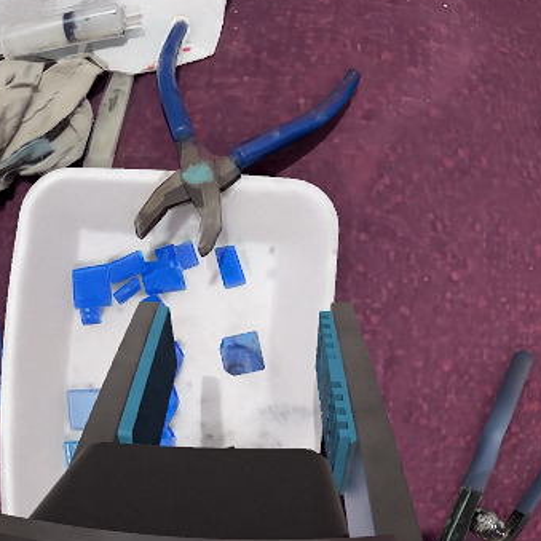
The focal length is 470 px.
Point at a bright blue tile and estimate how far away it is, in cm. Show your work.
Position in the image: (93, 292)
Opposite edges: (89, 266), (93, 306)
Span in pixels = √((93 − 89)² + (306 − 266)²) = 40 px
True span ≈ 2.0 cm
Depth = focal length × true span / span in pixels = 470 × 2.0 / 40 = 23.5 cm
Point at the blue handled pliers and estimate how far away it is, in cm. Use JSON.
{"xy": [195, 174], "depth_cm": 20.4}
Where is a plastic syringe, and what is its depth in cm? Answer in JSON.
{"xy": [98, 26], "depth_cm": 22.7}
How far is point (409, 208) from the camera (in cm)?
23.4
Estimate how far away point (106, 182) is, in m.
0.21
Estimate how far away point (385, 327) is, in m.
0.23
